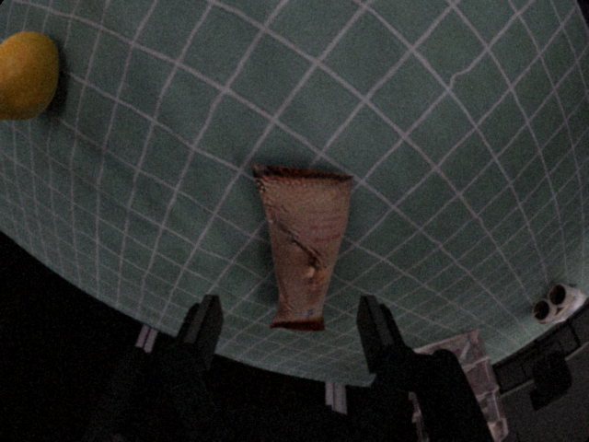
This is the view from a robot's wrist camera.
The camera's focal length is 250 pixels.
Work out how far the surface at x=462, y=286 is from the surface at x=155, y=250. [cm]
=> About 37.2 centimeters.
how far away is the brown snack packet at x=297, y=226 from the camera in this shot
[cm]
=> Estimated at 17.5 centimeters.
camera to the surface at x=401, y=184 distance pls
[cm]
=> I'd say 18.5 centimeters.
